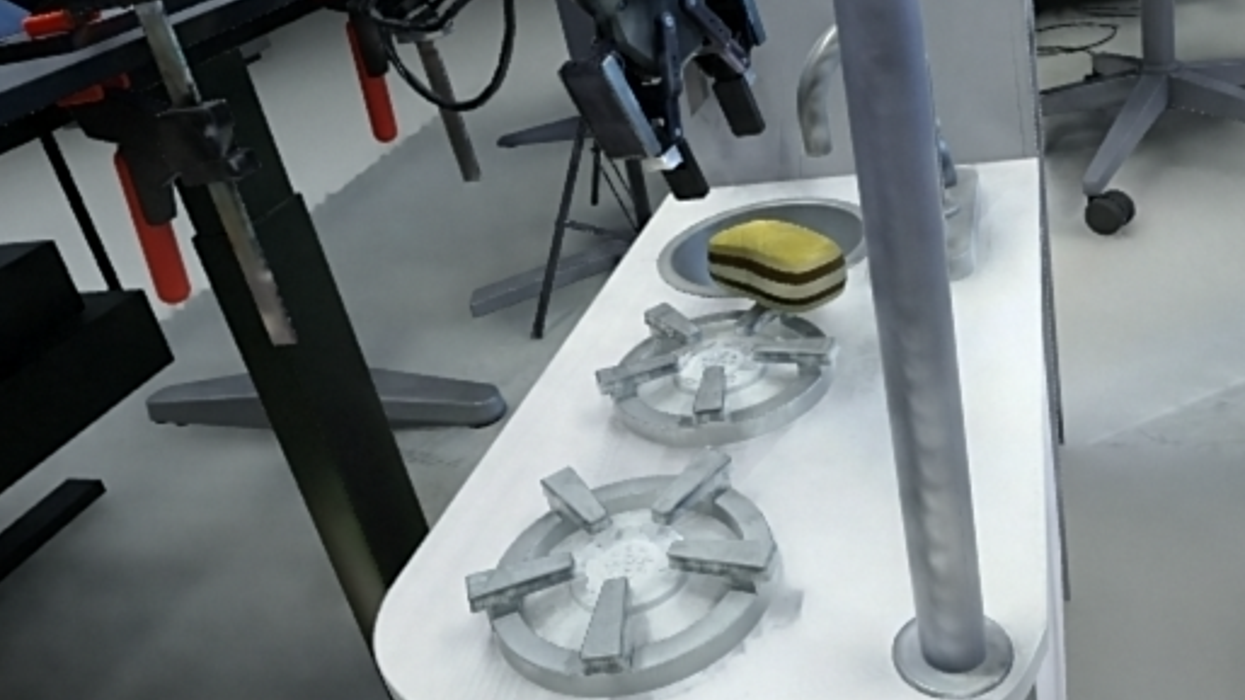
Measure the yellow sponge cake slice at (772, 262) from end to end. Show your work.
True size ≈ 8.7 cm
Endpoints: (710, 242), (845, 287)
Size in pixels = √((845 - 710)² + (287 - 242)²) = 142 px
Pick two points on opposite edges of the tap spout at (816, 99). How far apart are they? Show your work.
True size ≈ 7.5 cm
Endpoints: (811, 157), (822, 36)
Size in pixels = √((822 - 811)² + (157 - 36)²) = 121 px
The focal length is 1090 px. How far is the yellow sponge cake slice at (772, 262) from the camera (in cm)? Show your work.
Depth = focal length × true size / size in pixels = 1090 × 8.7 / 142 = 66.8 cm
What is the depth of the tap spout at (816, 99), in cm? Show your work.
Depth = focal length × true size / size in pixels = 1090 × 7.5 / 121 = 67.6 cm
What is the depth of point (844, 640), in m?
0.436
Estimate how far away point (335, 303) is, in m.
0.900
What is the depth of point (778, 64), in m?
0.866
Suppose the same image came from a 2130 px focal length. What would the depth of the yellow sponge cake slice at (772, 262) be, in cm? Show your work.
Depth = focal length × true size / size in pixels = 2130 × 8.7 / 142 = 130.5 cm
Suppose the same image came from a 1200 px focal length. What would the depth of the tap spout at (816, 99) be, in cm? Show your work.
Depth = focal length × true size / size in pixels = 1200 × 7.5 / 121 = 74.4 cm
